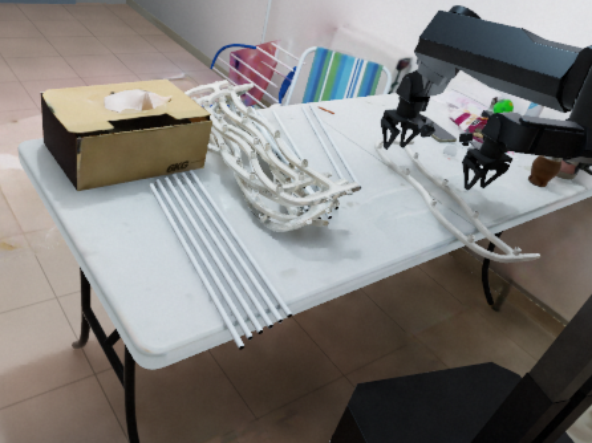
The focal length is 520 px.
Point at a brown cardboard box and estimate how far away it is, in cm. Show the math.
Pixel: (110, 169)
Edge pixels: (43, 141), (212, 126)
Size in the image = √((212 − 43)² + (141 − 126)²) = 170 px
Actual size ≈ 39.5 cm
Depth = focal length × actual size ÷ size in the image = 520 × 39.5 ÷ 170 = 120.8 cm
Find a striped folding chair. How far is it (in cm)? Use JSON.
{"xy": [356, 80], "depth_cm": 229.0}
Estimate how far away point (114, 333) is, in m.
1.344
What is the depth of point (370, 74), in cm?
228.1
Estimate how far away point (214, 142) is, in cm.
137.1
